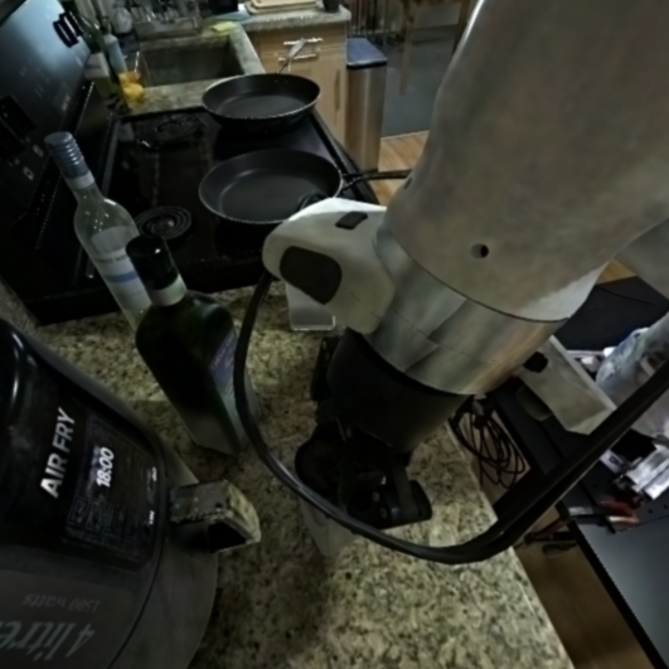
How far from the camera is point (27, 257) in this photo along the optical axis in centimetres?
57.0

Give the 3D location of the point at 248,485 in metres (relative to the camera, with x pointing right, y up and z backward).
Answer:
(-0.109, -0.191, -0.481)

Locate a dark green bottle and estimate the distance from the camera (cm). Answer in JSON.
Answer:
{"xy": [198, 349], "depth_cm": 34.8}

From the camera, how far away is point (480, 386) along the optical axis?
0.553 ft

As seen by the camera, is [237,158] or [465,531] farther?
[237,158]

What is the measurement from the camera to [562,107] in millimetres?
102

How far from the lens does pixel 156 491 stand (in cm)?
29.1

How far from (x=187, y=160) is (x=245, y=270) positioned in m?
0.44

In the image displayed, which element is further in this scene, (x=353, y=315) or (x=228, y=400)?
(x=228, y=400)

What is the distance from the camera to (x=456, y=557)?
6.71 inches

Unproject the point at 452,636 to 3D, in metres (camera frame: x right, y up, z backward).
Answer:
(0.117, -0.302, -0.385)

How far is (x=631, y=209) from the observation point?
11.3 cm

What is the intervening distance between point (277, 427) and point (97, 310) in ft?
1.32

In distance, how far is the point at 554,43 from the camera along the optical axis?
0.323 ft

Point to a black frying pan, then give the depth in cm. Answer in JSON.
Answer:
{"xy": [257, 177], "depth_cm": 85.1}

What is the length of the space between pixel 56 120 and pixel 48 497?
76.7cm

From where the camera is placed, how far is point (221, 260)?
68.4 cm

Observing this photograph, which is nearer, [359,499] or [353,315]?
[353,315]

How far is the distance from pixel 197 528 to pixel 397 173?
687mm
